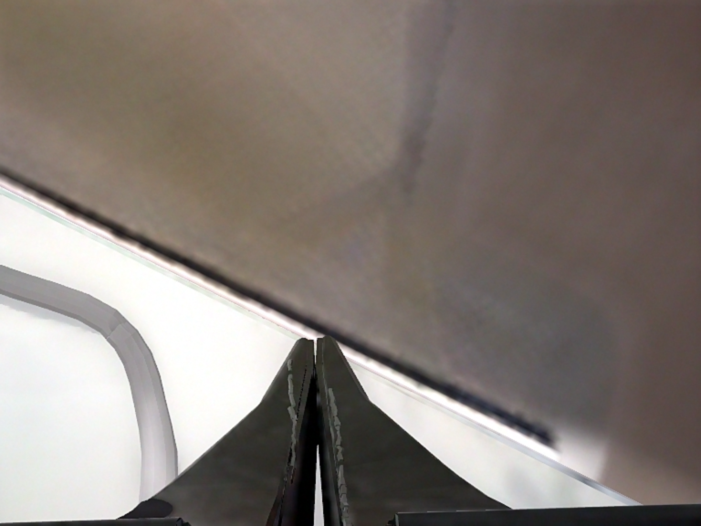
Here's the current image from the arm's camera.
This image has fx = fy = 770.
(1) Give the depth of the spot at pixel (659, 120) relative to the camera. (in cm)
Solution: Its depth is about 16.2 centimeters.
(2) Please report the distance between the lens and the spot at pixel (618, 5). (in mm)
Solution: I'd estimate 167 millimeters.
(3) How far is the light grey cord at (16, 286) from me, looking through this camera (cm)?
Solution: Roughly 14.6 centimeters from the viewpoint.
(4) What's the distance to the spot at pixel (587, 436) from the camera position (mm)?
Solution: 150 millimeters or so.
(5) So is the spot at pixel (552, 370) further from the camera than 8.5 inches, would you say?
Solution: no
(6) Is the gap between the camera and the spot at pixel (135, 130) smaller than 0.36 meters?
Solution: yes
